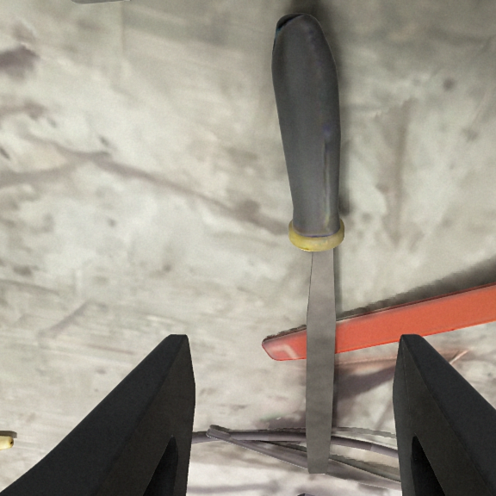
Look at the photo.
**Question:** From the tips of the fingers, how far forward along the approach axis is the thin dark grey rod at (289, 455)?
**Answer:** 0.069 m

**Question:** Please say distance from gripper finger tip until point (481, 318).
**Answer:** 0.091 m

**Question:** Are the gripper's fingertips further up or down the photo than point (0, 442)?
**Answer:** up

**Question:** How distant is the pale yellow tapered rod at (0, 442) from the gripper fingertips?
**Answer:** 0.175 m

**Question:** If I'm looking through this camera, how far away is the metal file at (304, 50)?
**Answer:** 0.109 m

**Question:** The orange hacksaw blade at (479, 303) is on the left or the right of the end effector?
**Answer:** right

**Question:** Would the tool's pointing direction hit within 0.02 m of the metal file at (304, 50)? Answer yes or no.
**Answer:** no

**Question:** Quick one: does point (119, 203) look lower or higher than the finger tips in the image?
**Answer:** higher

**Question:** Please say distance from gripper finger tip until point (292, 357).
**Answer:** 0.096 m

